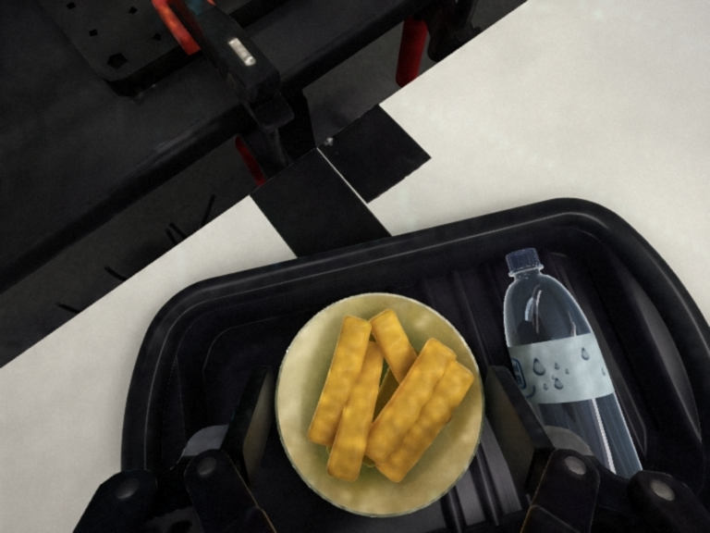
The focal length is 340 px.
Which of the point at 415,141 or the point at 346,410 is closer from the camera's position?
the point at 346,410

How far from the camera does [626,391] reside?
16.9 cm

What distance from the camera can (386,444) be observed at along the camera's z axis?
0.431 ft

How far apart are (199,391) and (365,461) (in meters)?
0.086

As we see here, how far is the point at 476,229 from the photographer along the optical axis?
0.162 m

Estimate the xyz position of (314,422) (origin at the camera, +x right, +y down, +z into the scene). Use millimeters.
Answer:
(-16, 63, 138)

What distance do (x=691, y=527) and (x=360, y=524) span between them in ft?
0.394

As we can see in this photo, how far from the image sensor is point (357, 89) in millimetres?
1169

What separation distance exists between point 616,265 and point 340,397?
0.147m

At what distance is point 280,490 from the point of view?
0.156 meters

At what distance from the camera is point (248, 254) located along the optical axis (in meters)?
0.190

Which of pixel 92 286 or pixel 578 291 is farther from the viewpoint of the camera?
pixel 92 286

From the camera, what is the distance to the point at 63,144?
187 millimetres

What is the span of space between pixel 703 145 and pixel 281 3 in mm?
276

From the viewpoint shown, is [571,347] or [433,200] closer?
[571,347]

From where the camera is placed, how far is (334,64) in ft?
0.730

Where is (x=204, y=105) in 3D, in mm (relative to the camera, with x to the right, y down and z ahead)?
(-86, -93, 194)

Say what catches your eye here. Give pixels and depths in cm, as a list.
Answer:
- toy chip [357, 333]: 13.9 cm
